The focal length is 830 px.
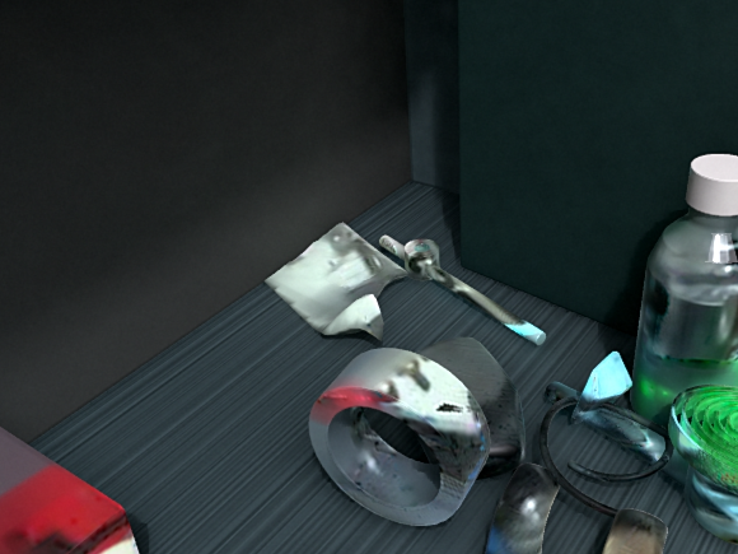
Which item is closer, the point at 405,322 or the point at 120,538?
the point at 120,538

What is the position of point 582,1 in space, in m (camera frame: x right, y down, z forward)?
(0.099, -0.128, 0.385)

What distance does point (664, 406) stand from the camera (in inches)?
14.88

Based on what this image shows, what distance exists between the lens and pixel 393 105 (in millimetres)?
587

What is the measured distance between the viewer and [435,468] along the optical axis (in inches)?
14.27

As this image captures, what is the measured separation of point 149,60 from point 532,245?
22.9 centimetres

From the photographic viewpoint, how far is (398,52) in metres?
0.57

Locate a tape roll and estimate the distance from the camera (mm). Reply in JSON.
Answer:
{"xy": [435, 415], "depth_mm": 315}

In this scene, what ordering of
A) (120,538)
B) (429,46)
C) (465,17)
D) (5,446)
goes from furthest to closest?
(429,46) → (465,17) → (5,446) → (120,538)

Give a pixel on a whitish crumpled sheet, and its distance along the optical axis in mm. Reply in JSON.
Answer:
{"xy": [348, 271], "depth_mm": 522}

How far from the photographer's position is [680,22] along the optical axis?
0.36 meters

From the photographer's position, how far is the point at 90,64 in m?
0.38

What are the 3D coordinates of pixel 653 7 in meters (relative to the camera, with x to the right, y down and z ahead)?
(0.125, -0.118, 0.363)

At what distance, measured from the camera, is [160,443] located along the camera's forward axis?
0.41 metres

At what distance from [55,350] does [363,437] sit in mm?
161

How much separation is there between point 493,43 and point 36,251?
0.25 m

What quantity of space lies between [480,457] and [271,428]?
12.2 cm

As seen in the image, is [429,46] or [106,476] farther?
[429,46]

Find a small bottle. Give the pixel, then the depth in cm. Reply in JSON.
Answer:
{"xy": [714, 303], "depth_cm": 34.1}

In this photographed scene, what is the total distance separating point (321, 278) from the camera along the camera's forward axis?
1.715 ft
